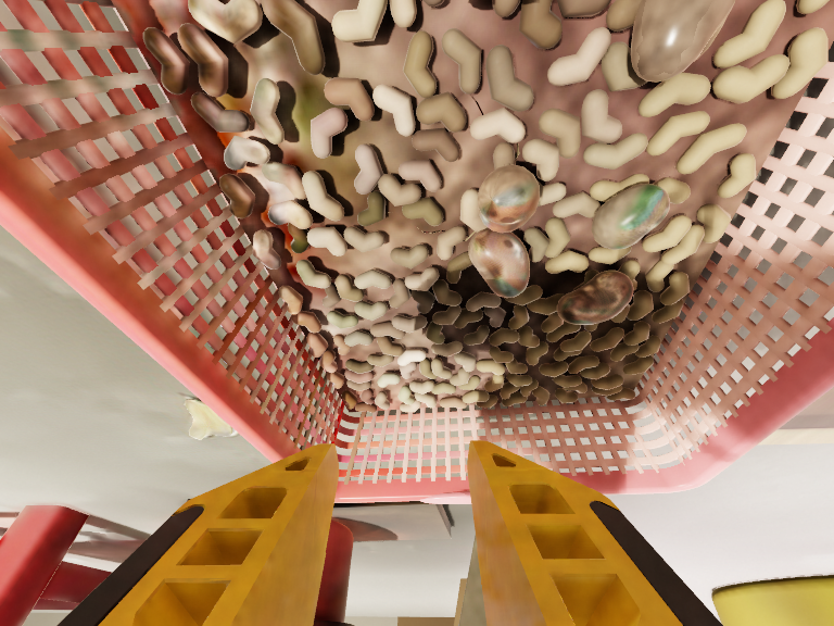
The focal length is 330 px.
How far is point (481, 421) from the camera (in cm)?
31.1
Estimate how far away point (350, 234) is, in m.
0.145
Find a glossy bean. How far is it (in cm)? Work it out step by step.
Location: (495, 253)
Opposite edges: (481, 230), (524, 289)
Size in the image = √((524 - 481)² + (289 - 230)²) = 73 px
Real size ≈ 3.2 cm
Distance = focal length · real size / size in the image = 330 · 3.2 / 73 = 14.5 cm
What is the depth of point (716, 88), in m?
0.108
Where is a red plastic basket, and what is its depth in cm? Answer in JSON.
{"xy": [111, 276], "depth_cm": 10.0}
